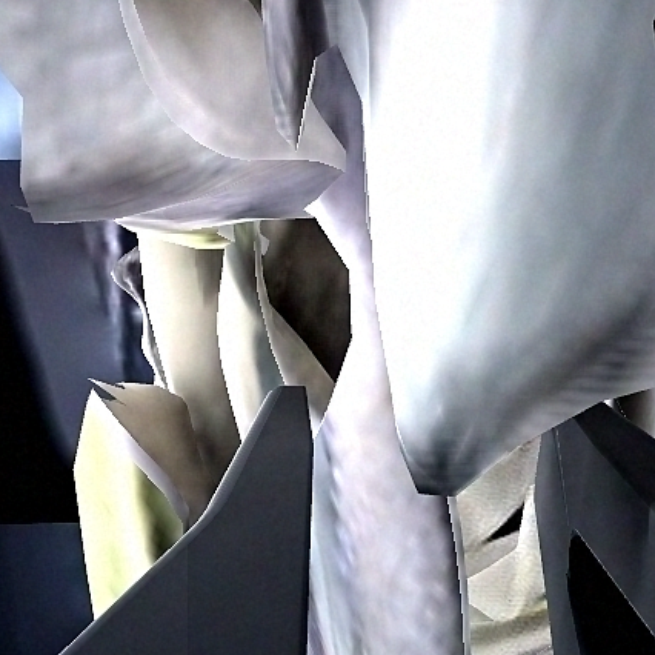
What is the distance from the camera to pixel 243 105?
0.133 meters

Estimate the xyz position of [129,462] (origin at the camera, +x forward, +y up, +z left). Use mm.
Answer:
(164, -16, 23)

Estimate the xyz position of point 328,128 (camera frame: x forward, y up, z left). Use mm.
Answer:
(147, 21, 0)

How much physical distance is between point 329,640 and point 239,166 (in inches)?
3.19

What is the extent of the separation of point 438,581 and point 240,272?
0.044 metres

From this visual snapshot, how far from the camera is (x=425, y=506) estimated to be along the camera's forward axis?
163 millimetres

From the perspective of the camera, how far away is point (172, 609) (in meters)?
0.084

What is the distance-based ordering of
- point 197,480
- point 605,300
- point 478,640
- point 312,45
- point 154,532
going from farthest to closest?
point 478,640 > point 197,480 > point 154,532 > point 312,45 > point 605,300

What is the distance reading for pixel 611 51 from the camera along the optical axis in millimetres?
94

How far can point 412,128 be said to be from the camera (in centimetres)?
10.2

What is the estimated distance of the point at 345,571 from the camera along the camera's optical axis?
174mm

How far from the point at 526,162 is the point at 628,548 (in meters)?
0.032

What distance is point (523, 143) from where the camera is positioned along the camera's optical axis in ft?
0.317

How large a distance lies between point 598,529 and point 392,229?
0.103 ft

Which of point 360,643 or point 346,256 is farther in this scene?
point 360,643

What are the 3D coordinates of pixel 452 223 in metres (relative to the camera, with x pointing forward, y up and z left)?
(0.100, 0.007, -0.009)

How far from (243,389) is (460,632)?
4.1cm

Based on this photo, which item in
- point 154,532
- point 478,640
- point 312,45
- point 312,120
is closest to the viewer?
point 312,45

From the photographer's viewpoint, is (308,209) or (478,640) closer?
(308,209)

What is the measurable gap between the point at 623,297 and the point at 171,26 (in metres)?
0.053

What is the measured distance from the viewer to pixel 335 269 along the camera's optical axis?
0.186m

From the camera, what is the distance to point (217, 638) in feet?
0.263

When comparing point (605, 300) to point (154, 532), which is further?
point (154, 532)
